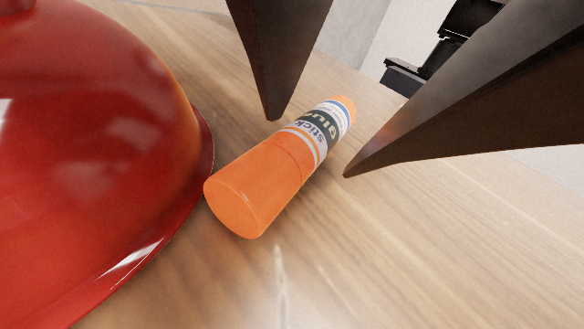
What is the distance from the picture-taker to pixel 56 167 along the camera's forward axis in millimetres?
40

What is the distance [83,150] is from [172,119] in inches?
1.11

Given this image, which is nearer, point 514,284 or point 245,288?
point 245,288

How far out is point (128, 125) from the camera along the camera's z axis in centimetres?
5.3

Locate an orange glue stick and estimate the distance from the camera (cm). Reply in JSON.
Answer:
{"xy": [319, 127], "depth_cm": 9.2}

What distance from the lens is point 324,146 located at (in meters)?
0.091

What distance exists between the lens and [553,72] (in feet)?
0.074

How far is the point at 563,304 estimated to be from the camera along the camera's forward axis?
87mm

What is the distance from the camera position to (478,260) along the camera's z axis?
9.2cm

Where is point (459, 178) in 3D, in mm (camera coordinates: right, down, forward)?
(123, 10, 141)

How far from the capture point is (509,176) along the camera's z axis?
6.47 inches

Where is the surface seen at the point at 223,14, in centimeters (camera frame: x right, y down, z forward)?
(-11.9, -25.9, 33.1)

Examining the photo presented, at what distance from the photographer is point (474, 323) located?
71 mm

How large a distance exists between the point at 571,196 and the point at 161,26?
1.408 feet

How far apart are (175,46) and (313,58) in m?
0.175

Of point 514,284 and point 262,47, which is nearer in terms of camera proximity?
point 262,47

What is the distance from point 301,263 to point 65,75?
0.084m

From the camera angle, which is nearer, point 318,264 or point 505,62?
point 505,62
